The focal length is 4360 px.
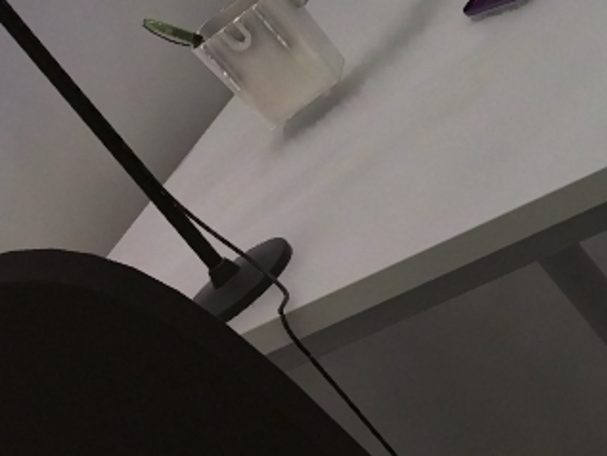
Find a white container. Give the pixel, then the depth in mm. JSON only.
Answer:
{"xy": [301, 66], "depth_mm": 3731}

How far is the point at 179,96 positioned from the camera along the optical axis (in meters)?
4.045

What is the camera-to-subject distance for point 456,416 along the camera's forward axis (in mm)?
4154

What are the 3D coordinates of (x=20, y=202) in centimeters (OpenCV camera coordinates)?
(-25.2, -2.3, 387.6)

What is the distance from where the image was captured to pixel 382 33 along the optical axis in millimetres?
3839

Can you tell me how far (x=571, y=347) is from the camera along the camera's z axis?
4.289 meters

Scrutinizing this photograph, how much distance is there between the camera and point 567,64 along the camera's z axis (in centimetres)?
336.7

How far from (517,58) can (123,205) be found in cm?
59.6

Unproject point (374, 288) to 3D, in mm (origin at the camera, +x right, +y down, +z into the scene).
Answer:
(53, 45, 3278)

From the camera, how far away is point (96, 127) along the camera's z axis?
3.424 meters

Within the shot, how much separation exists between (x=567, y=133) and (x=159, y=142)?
0.855 m

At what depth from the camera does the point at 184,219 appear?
11.320 feet

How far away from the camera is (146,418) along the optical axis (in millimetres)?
2328
